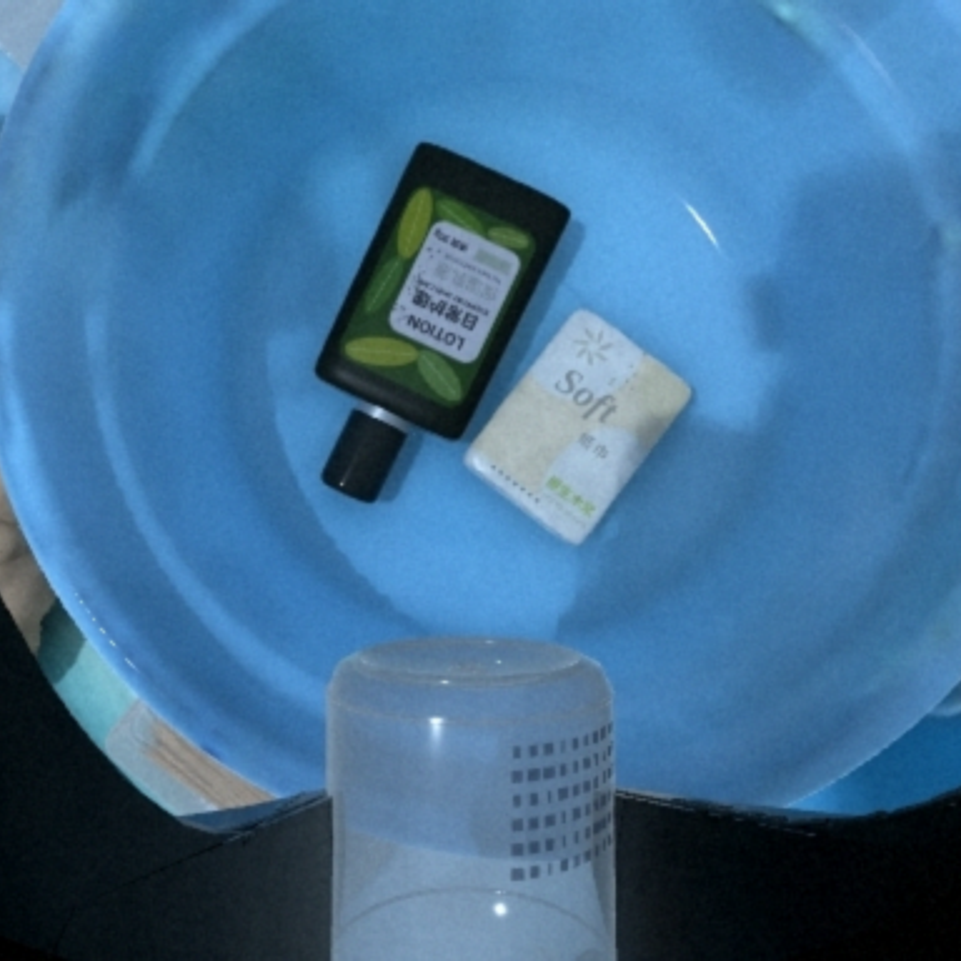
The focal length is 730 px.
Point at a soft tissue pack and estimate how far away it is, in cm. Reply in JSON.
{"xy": [576, 404], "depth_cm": 23.9}
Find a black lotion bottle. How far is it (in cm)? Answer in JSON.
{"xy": [416, 311], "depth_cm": 23.6}
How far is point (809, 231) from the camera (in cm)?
22.6
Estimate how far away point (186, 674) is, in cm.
16.4
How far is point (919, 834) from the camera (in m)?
0.044
